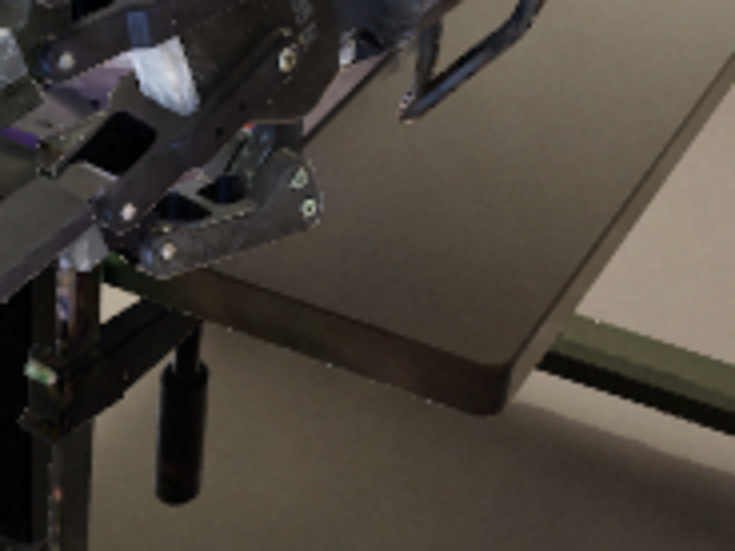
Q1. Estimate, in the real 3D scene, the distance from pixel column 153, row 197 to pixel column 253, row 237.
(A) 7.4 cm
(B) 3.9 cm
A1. (B) 3.9 cm

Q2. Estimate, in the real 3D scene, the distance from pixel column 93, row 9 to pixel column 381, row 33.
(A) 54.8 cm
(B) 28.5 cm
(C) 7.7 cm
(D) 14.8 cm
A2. (C) 7.7 cm

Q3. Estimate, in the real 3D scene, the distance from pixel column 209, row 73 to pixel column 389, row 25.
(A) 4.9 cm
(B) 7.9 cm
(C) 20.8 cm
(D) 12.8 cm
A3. (A) 4.9 cm

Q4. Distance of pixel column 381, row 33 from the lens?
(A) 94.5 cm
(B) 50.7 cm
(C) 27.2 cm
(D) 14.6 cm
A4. (B) 50.7 cm

